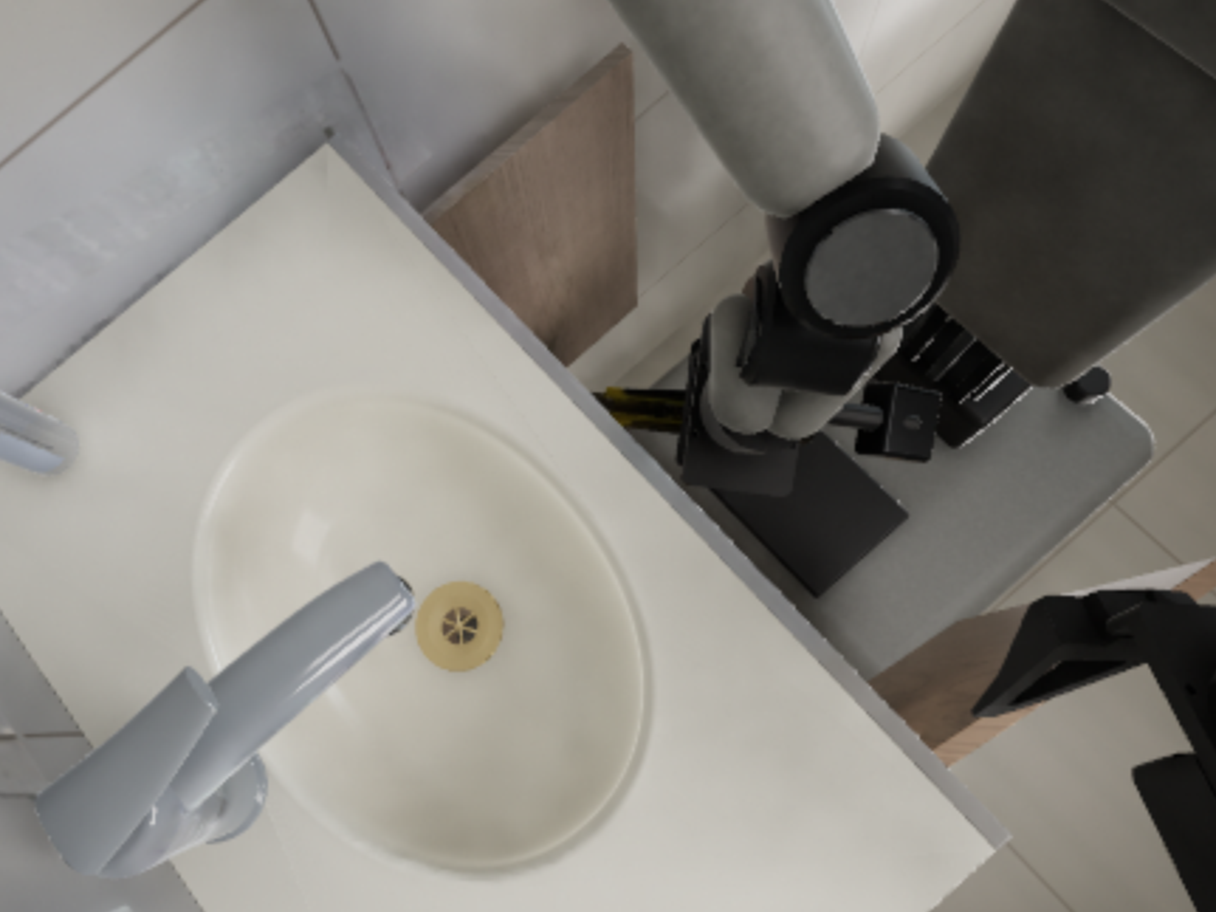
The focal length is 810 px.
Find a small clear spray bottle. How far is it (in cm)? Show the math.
Location: (38, 447)
Endpoints: (2, 459), (24, 404)
Apparent size = sqrt((24 - 2)**2 + (459 - 404)**2) = 59 px
True size ~ 3.2 cm
Depth = focal length * true size / apparent size = 810 * 3.2 / 59 = 43.9 cm
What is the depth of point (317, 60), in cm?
45.4
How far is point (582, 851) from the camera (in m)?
0.39
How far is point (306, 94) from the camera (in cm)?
46.6
